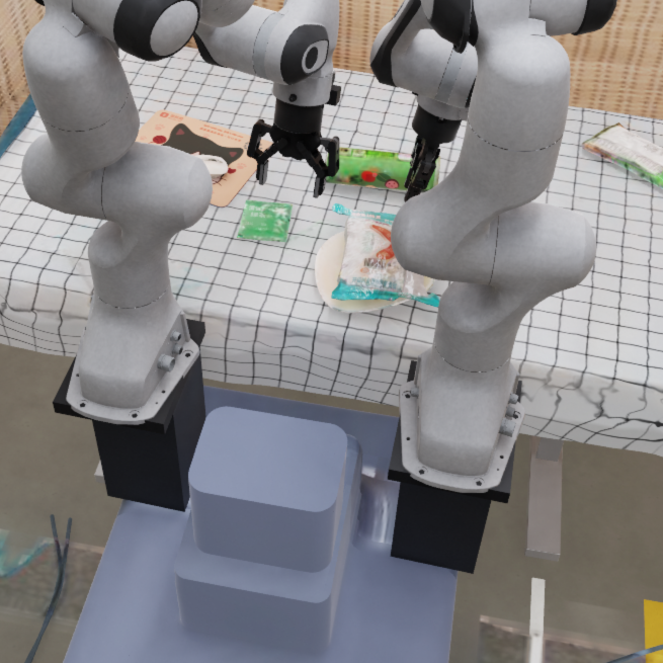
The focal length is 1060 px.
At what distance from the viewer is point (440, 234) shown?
1.28 m

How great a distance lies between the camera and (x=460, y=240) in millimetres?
1269

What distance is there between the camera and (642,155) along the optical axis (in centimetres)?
196.3

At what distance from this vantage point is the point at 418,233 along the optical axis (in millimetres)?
1293

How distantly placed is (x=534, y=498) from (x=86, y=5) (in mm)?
1578

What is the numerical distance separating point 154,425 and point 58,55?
613 mm

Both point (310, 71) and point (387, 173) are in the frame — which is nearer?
point (310, 71)

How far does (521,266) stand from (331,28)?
1.596 feet

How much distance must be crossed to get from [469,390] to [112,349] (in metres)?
0.51

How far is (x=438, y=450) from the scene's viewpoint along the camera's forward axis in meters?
1.47

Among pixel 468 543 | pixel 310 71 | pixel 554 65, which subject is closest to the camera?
pixel 554 65

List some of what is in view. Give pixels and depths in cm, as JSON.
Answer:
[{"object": "snack bag", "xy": [654, 158], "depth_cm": 196.2}, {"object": "green sachet", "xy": [263, 226], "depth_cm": 184.6}]

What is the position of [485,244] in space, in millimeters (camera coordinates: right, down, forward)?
(187, -106, 1283)

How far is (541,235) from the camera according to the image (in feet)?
4.21

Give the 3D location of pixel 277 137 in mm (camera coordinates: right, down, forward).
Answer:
(-84, -305, 1641)

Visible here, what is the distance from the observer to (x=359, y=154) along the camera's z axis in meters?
1.89

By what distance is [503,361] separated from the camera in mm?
1453

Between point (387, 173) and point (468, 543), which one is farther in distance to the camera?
point (387, 173)
